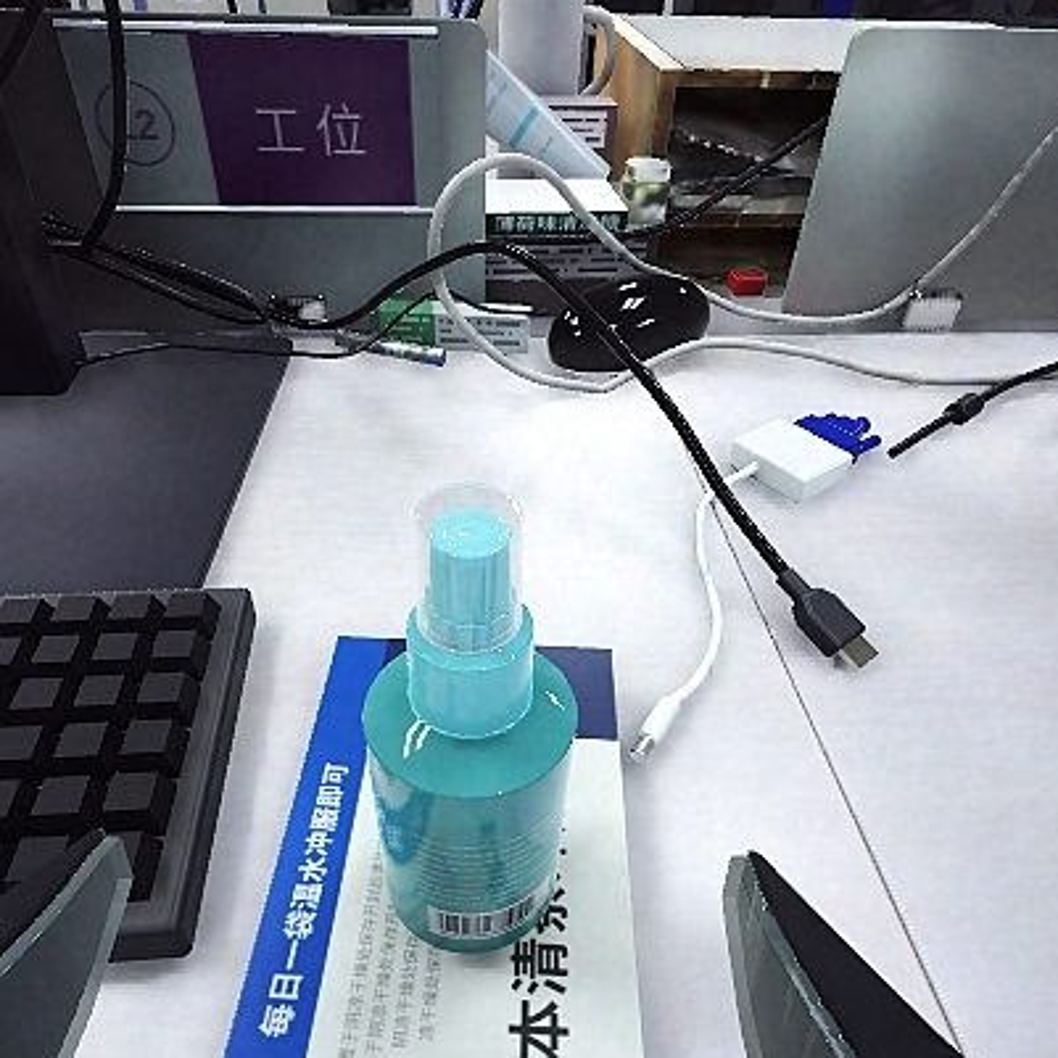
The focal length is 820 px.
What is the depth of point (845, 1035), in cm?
7.8
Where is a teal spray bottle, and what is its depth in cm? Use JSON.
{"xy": [473, 882], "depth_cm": 18.2}
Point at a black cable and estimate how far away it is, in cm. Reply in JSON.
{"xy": [850, 645], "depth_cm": 31.6}
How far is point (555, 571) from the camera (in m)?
0.355
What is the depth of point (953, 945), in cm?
23.5
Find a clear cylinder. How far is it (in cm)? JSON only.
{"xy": [457, 555], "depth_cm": 13.6}
